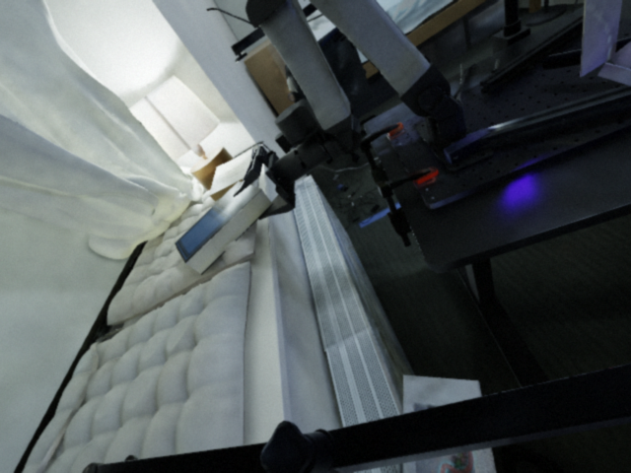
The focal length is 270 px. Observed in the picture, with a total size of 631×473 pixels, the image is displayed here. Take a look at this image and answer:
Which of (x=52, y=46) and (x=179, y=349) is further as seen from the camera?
(x=52, y=46)

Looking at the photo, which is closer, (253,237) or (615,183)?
(615,183)

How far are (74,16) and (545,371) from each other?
177.8 centimetres

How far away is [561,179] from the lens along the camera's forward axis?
36.1 centimetres

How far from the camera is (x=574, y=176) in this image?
355 mm

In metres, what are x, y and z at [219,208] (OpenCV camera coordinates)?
(-0.225, -0.065, 0.620)

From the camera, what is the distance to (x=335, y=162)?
2.305m

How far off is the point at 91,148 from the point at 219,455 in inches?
30.25

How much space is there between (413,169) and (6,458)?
0.832 metres

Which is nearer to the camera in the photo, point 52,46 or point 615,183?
point 615,183

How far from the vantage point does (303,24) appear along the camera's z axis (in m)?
0.384

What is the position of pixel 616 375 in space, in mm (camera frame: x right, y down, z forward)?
(154, 71, 137)

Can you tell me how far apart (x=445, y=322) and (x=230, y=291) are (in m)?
0.889

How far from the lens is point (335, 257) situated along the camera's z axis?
0.766 metres

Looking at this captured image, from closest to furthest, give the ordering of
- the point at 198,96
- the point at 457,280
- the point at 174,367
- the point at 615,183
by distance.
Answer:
the point at 615,183, the point at 174,367, the point at 198,96, the point at 457,280

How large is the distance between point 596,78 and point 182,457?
28.93 inches

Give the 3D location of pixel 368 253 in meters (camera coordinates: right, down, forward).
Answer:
(0.285, 0.094, 1.447)

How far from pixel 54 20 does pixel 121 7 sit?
201 mm

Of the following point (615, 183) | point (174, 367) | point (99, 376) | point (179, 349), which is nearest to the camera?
point (615, 183)

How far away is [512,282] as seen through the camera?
3.312 feet

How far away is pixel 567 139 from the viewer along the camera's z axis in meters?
0.384

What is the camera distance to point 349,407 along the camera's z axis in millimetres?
495

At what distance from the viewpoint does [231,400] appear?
346 millimetres
